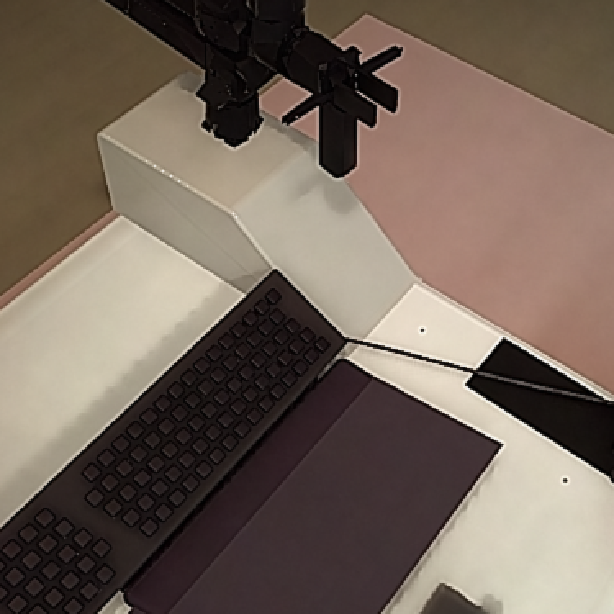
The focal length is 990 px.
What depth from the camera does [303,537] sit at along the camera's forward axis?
1.010 meters

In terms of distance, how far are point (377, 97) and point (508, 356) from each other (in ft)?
1.195

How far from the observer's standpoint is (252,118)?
1175 millimetres

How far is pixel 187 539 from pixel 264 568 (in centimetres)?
8.6

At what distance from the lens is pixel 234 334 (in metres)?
1.076

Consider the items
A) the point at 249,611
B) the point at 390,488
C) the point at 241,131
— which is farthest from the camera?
the point at 241,131

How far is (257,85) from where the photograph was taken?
1101 millimetres

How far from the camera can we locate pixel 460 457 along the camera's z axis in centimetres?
104.4

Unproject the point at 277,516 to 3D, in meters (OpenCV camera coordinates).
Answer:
(-0.029, 0.212, 1.030)

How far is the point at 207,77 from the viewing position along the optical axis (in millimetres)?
1140

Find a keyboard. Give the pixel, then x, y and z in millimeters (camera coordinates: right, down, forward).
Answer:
[249,365], at (-60, 62, 1076)

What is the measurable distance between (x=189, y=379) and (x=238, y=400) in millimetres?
56

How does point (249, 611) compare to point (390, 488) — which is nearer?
point (249, 611)

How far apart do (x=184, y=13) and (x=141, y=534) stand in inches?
22.17

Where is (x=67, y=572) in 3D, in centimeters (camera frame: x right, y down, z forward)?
(-21.5, 24.0, 94.9)

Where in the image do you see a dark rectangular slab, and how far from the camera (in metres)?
(370,508), 1.020 metres

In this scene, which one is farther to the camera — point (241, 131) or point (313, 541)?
point (241, 131)

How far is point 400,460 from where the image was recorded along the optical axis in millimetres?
1053

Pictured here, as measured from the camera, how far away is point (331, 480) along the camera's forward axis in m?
1.049
